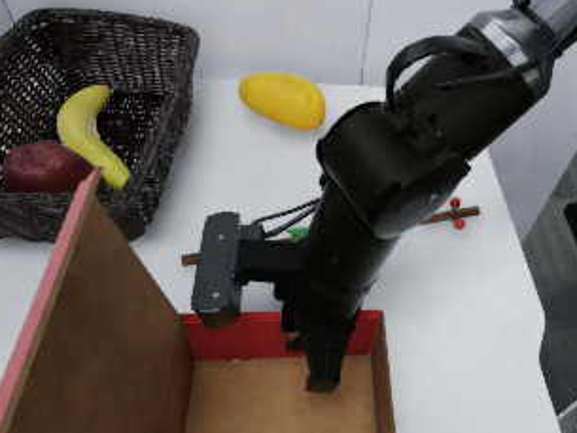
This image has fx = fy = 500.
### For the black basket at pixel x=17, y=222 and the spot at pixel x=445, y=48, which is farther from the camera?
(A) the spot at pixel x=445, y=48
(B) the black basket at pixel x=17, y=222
(B) the black basket at pixel x=17, y=222

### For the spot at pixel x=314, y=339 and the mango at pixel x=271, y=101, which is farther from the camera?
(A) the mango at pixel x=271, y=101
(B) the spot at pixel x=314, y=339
(A) the mango at pixel x=271, y=101

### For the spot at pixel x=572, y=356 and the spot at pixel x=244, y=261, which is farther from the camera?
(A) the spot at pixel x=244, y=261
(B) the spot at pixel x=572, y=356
(B) the spot at pixel x=572, y=356

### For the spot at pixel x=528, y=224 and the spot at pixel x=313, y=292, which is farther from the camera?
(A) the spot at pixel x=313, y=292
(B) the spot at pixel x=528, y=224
(B) the spot at pixel x=528, y=224

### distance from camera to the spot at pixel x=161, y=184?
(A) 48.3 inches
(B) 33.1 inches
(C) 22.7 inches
(C) 22.7 inches

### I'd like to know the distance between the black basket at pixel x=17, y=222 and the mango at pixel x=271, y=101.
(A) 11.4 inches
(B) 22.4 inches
(A) 11.4 inches

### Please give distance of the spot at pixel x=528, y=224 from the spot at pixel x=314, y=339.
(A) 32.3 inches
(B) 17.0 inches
(A) 32.3 inches

